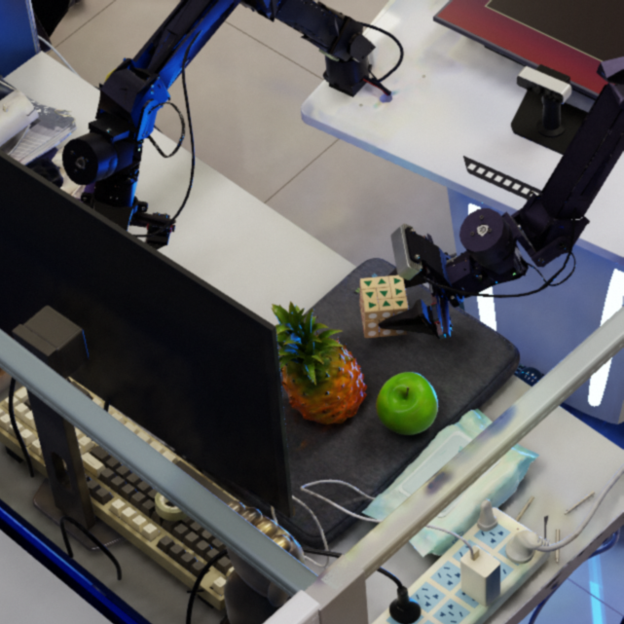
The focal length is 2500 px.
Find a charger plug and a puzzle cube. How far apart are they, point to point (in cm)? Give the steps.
Charger plug: at (481, 577), depth ≈ 304.7 cm
Puzzle cube: at (385, 303), depth ≈ 329.7 cm
Gap in the image plane ≈ 35.6 cm
Depth gap = 329.7 - 304.7 = 25.0 cm
Total distance = sqrt(gap in the image plane^2 + depth gap^2) = sqrt(35.6^2 + 25.0^2) = 43.5 cm
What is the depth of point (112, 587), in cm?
319.4
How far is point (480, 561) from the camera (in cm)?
305.6
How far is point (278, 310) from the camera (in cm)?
316.0
